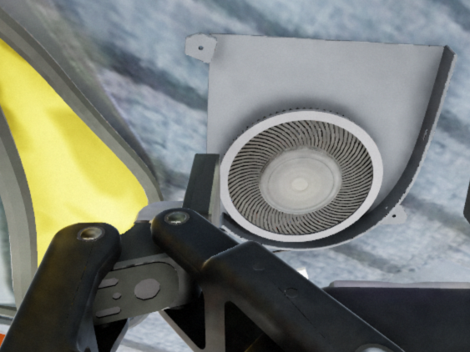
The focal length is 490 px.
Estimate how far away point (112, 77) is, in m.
0.168
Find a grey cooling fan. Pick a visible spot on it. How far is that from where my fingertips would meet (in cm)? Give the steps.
Where the fingertips would meet: at (338, 165), depth: about 17.3 cm
Grey cooling fan: at (321, 166), depth: about 18.0 cm
Ahead = object depth - fingertip depth = 18.0 - 17.3 = 0.7 cm
Right of the fingertips: about -0.5 cm
Down from the fingertips: about 0.1 cm
Distance = sqrt(ahead^2 + right^2 + down^2) = sqrt(0.7^2 + (-0.5)^2 + 0.1^2) = 0.9 cm
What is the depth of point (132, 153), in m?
0.173
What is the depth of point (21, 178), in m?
0.144
